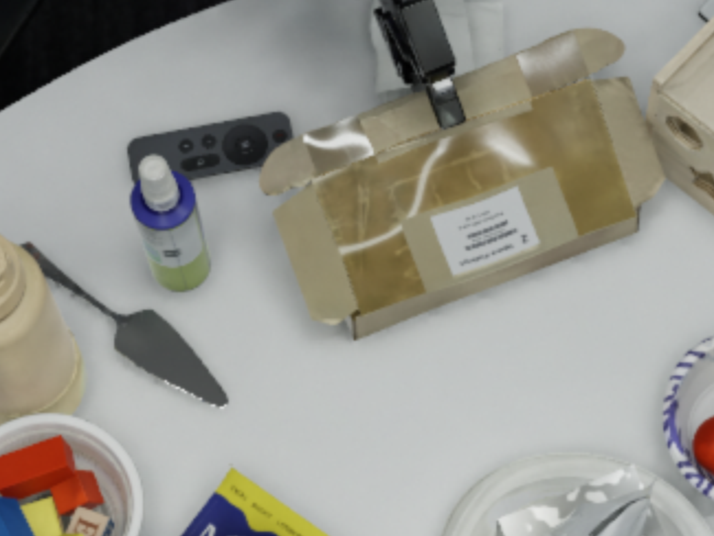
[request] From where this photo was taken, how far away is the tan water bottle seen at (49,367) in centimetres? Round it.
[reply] 167
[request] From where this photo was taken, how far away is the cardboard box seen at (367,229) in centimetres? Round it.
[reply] 173
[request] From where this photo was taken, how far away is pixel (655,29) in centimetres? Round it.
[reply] 189
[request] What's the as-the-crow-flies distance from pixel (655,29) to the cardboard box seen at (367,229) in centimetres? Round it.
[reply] 35
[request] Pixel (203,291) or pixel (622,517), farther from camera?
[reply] pixel (203,291)
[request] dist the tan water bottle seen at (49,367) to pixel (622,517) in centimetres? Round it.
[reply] 47
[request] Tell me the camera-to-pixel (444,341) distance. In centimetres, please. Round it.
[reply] 178
